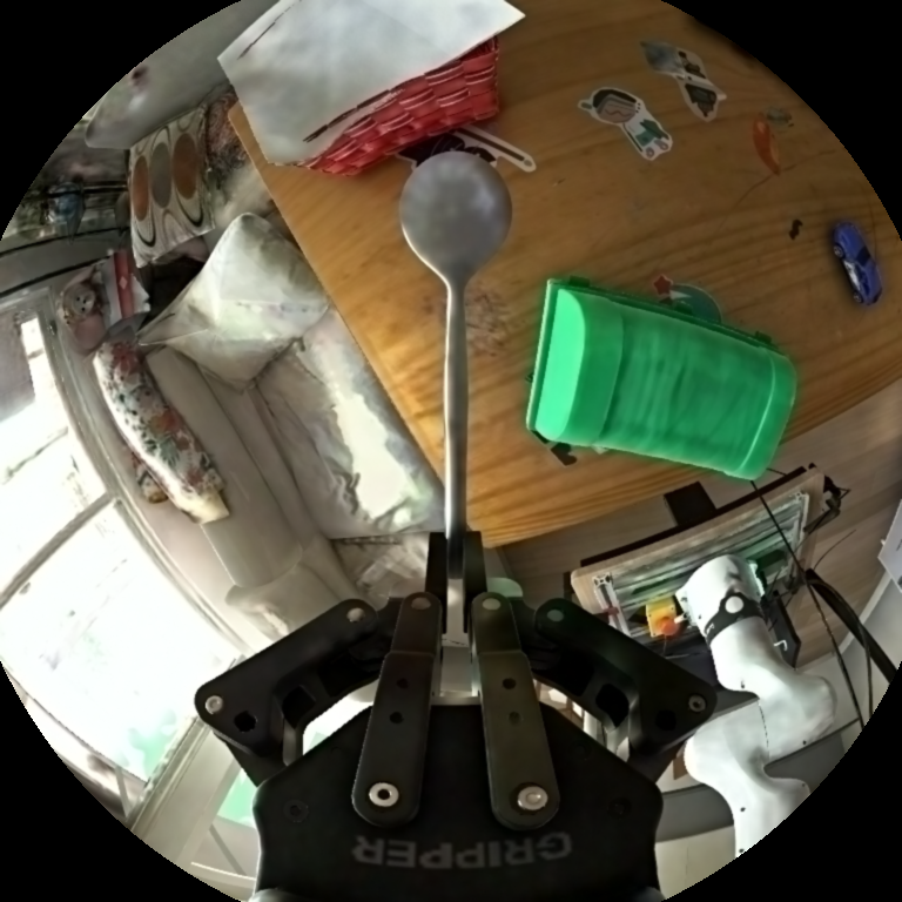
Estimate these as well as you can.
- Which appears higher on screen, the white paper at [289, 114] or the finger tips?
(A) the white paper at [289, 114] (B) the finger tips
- (A) the white paper at [289, 114]
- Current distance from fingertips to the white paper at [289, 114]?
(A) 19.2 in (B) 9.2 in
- (B) 9.2 in
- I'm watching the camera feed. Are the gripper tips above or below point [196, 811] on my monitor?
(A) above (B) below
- (A) above
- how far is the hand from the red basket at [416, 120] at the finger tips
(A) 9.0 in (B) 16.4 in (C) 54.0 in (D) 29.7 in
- (A) 9.0 in
